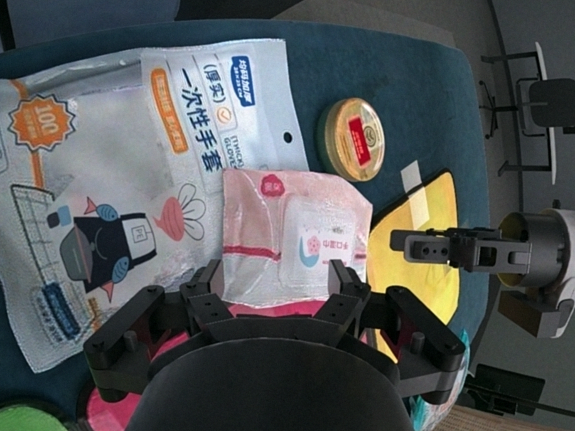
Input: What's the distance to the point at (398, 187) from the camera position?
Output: approximately 39.0 centimetres
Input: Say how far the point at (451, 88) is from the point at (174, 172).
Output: approximately 53.3 centimetres
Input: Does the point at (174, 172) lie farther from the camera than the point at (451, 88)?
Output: no
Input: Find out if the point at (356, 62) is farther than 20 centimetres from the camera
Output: yes
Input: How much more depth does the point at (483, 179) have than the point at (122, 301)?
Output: approximately 48.9 centimetres
